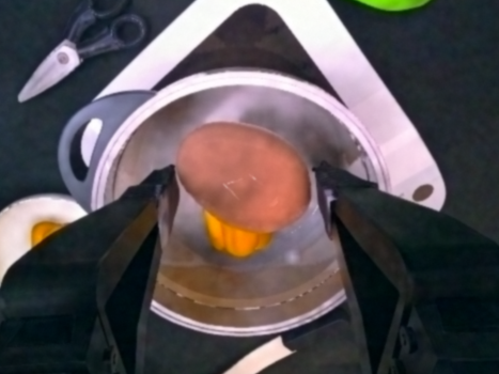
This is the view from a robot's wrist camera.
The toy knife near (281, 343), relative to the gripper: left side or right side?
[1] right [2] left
[1]
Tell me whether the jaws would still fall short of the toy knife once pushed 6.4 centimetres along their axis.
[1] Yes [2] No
[2]
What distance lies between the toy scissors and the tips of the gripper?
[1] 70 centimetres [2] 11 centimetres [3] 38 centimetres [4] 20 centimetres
[2]
